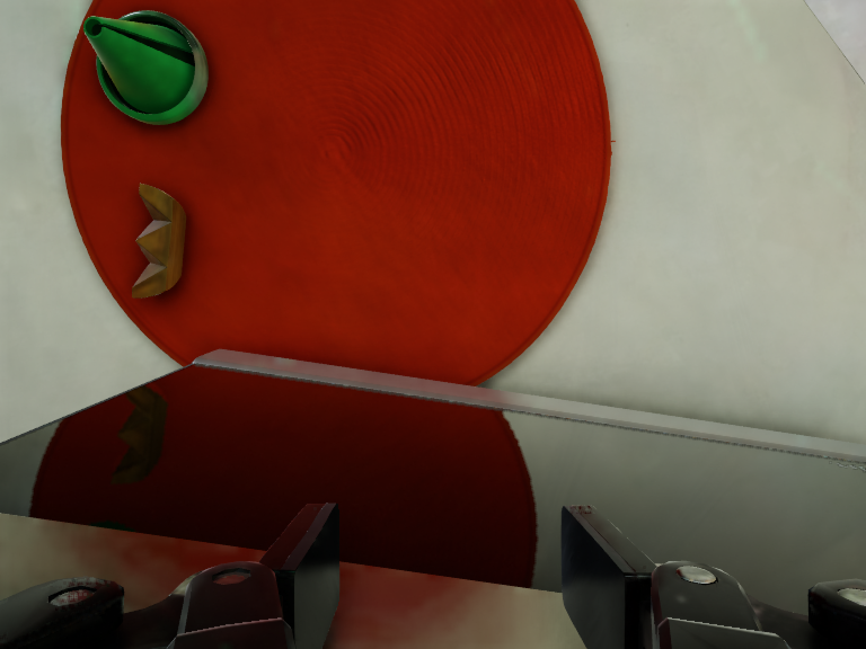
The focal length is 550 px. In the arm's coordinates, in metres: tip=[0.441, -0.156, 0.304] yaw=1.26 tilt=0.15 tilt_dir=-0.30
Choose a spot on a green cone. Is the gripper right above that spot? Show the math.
Green cone: pixel (165, 63)
Going straight down, the gripper lands at: (439, 353)
Gap right in the image: about -0.173 m
Gap up in the image: about 0.187 m
Image right, in the arm's axes = (cos(yaw), sin(yaw)) = (cos(1.26), sin(1.26)) = (0.306, 0.952)
Image up, in the arm's axes = (-sin(yaw), cos(yaw)) = (-0.952, 0.306)
Move = gap right * image right + gap up * image up = -0.173 * (0.306, 0.952) + 0.187 * (-0.952, 0.306) = (-0.231, -0.107) m
New position = tip + move = (0.441, -0.156) + (-0.231, -0.107) = (0.210, -0.263) m
Distance to move = sqrt((-0.231)^2 + (-0.107)^2) = 0.255 m
Lined up (within 0.02 m)? 0.255 >= 0.02, so no
